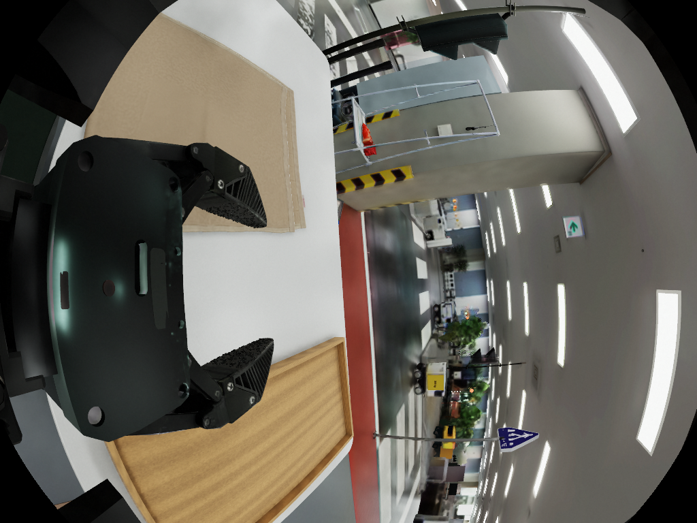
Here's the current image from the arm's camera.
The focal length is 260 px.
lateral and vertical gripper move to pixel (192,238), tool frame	left 14.0 cm; up 5.0 cm
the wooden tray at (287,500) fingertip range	40.9 cm
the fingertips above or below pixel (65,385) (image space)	above
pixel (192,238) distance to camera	28.3 cm
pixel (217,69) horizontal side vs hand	left
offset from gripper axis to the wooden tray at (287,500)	left 6.4 cm; down 38.7 cm
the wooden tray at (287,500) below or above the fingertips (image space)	below
